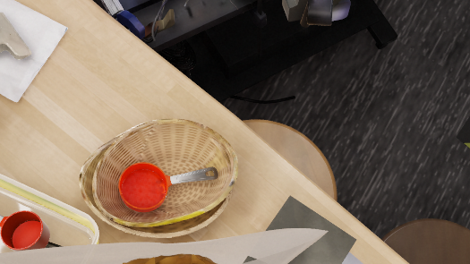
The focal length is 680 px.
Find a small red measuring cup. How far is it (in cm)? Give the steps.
Location: (27, 224)
Edge pixels: (9, 247), (15, 213)
Apparent size = sqrt((15 - 9)^2 + (247 - 213)^2) = 35 px
True size: about 5.1 cm
Distance = focal length * true size / apparent size = 680 * 5.1 / 35 = 99.1 cm
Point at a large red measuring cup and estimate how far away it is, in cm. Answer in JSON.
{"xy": [152, 186], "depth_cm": 106.1}
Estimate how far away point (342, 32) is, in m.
2.228
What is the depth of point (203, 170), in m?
1.061
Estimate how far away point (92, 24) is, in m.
1.138
